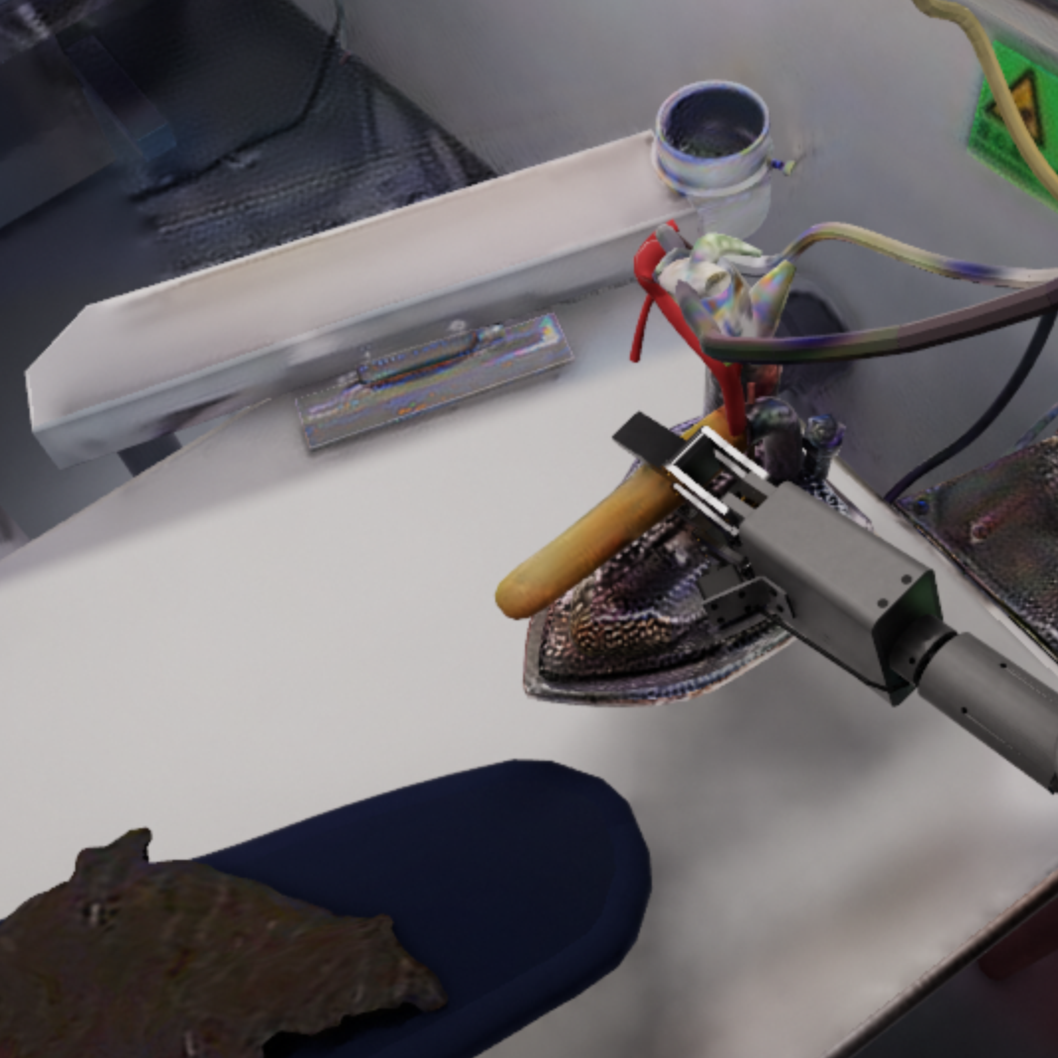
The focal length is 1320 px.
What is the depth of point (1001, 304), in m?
0.418
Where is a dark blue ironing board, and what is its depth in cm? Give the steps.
Position in the image: (502, 837)
Opposite edges: (394, 788), (493, 1046)
Span in pixels = √((493 - 394)² + (1046 - 788)²) = 276 px
True span ≈ 17.5 cm
Distance = focal length × true span / span in pixels = 1320 × 17.5 / 276 = 83.7 cm
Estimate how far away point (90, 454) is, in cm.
124.9
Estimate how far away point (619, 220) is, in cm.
120.2
